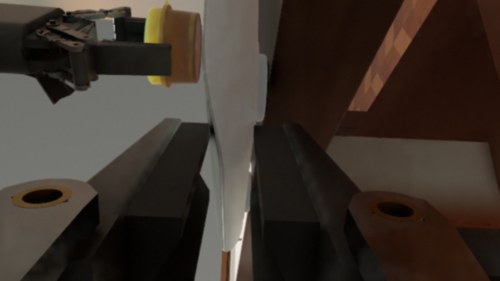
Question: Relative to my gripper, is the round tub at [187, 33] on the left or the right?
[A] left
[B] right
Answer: A

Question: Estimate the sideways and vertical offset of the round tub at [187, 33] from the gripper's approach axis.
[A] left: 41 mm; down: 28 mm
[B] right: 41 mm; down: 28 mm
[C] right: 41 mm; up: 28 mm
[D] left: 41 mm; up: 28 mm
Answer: D

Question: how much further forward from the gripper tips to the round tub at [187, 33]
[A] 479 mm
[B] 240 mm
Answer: B

